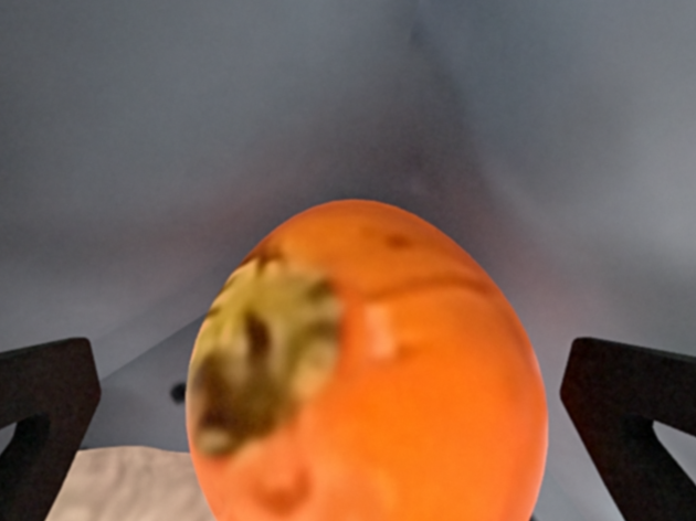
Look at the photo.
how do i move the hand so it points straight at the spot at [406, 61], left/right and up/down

The move is 16 mm right and 57 mm up.

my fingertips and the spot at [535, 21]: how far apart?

69 mm in a straight line.

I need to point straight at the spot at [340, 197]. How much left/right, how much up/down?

Slide 5 mm right and 23 mm up.

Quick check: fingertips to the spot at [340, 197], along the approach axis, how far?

The spot at [340, 197] is 58 mm ahead.

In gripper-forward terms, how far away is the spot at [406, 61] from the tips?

Close to 27 mm.

